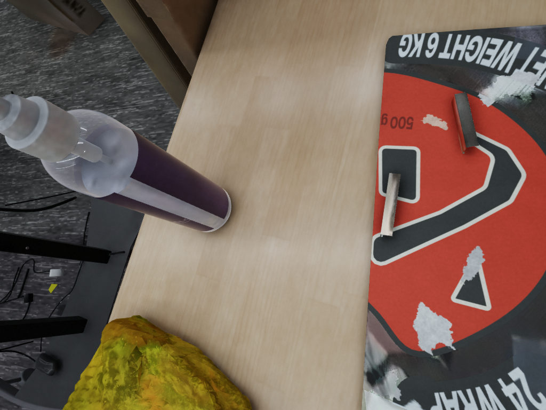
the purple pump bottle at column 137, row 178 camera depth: 179 millimeters
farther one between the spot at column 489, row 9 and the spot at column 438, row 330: The spot at column 489, row 9
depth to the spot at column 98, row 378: 252 millimeters
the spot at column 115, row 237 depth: 1245 millimeters
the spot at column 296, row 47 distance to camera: 317 millimeters
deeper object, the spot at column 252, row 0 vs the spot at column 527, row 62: The spot at column 252, row 0
